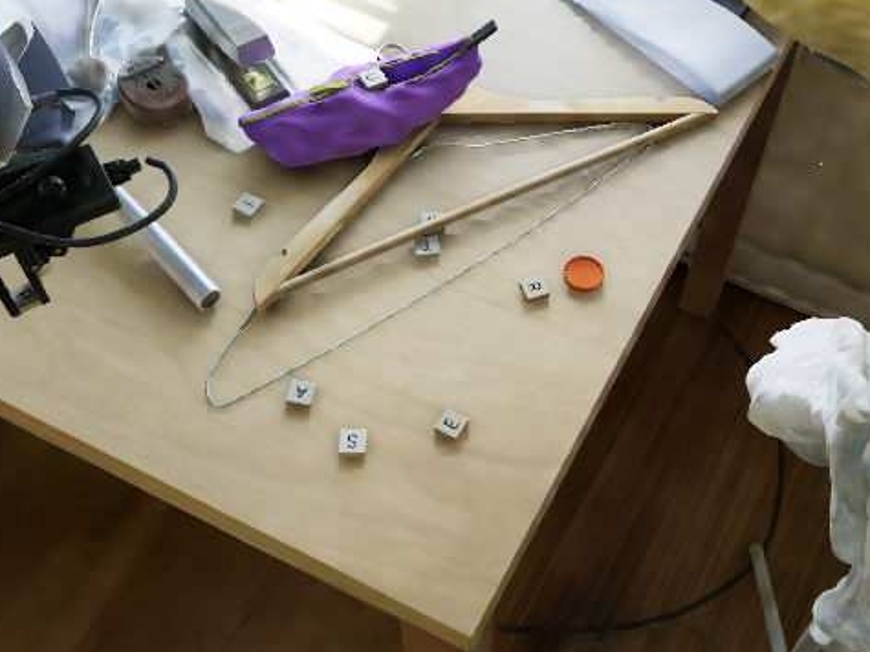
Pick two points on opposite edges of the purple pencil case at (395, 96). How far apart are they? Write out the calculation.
Physical size ≈ 19.7 cm
Edges: (253, 141), (479, 70)
Apparent size = √((479 − 253)² + (141 − 70)²) = 237 px
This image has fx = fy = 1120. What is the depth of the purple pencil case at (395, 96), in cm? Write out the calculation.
Depth = focal length × physical size / apparent size = 1120 × 19.7 / 237 = 93.1 cm
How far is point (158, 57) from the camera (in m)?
0.998
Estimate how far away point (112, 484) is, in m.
1.589
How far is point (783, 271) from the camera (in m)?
1.762
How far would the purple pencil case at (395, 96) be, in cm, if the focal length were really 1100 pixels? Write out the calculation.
Depth = focal length × physical size / apparent size = 1100 × 19.7 / 237 = 91.4 cm
